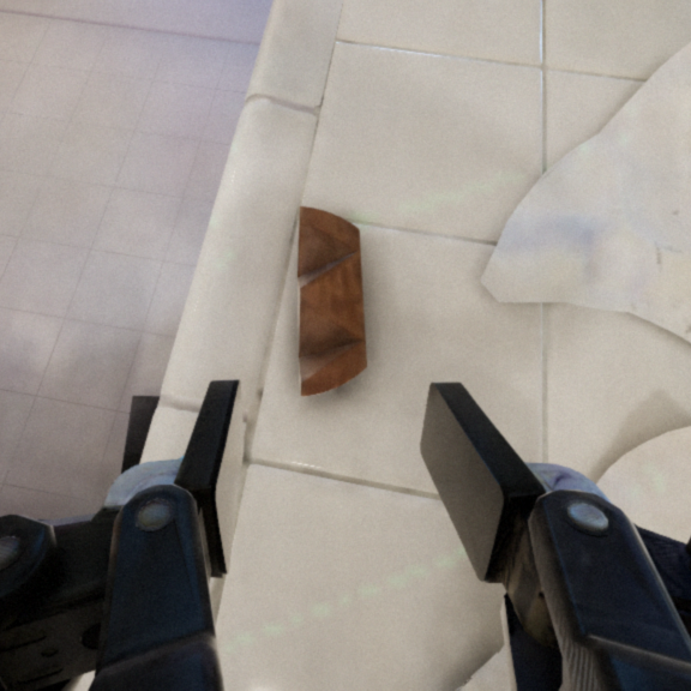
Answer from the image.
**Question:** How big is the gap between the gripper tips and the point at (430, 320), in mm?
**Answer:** I estimate 87 millimetres.

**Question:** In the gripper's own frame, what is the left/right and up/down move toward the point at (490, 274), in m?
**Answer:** Shift 0.073 metres right and 0.013 metres up.

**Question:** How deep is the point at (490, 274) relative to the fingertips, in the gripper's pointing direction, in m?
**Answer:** 0.080 metres from the fingertips.

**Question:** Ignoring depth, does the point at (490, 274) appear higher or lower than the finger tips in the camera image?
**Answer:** In the camera image, the point at (490, 274) appears higher than the finger tips.

